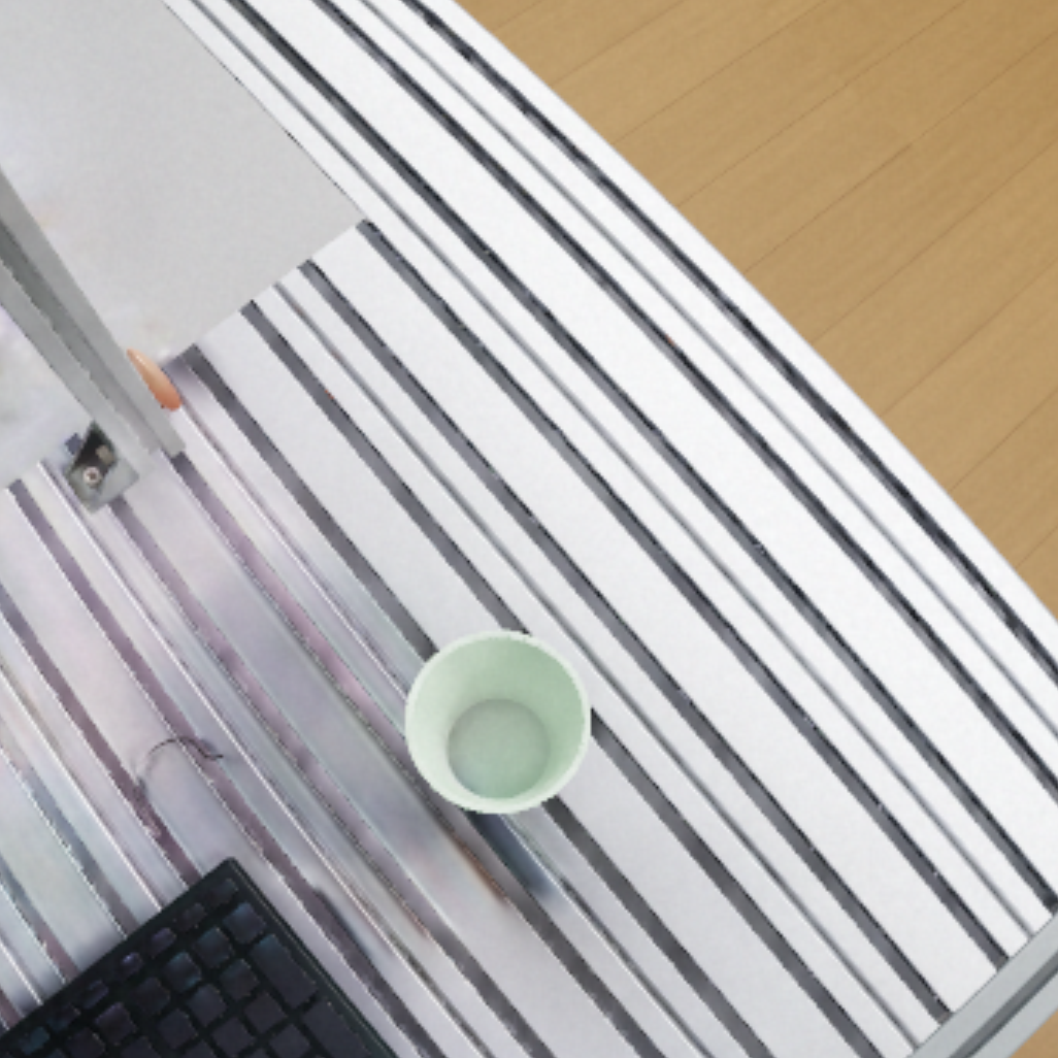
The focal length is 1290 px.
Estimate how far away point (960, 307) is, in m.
1.478
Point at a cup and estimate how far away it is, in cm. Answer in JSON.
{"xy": [490, 688], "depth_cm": 61.1}
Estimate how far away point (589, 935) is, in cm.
58.8
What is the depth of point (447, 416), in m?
0.677
